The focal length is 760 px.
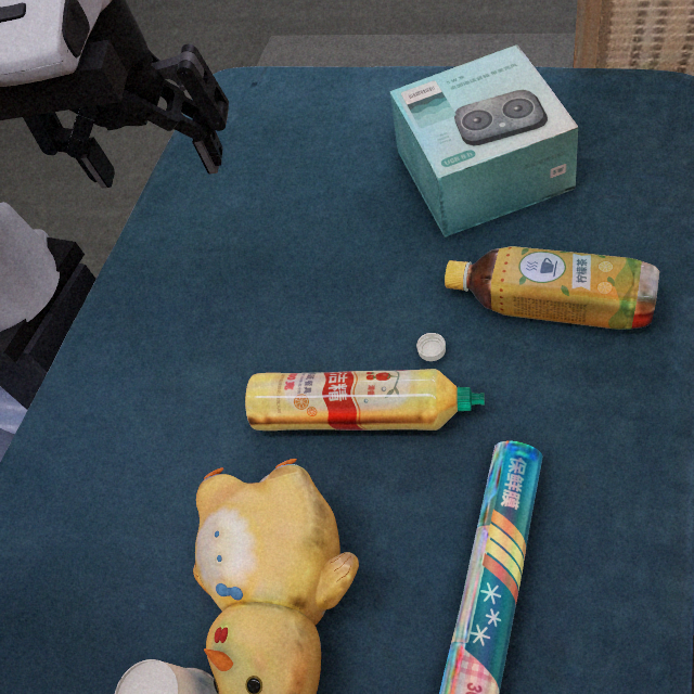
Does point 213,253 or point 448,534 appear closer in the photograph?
point 448,534

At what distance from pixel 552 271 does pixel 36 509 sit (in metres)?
0.583

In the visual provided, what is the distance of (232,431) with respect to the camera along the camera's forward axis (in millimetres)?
803

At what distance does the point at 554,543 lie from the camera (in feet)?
2.213

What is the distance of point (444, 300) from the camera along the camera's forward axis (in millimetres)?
841

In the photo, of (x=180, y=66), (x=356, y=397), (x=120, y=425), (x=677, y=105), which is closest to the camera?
(x=180, y=66)

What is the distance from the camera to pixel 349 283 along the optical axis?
0.880 m

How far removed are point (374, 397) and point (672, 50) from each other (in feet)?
2.076

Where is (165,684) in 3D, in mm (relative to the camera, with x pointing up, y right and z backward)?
(-262, -141, -594)

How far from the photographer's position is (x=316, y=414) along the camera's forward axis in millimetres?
741

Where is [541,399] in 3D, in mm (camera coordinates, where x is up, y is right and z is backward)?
(-52, 192, -753)

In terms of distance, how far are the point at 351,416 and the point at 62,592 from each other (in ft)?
1.077

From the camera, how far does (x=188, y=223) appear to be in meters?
0.986

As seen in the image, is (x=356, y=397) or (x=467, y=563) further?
(x=356, y=397)

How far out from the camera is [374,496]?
0.732m

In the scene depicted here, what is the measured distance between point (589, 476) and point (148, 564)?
0.426 m

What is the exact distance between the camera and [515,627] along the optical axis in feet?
2.110
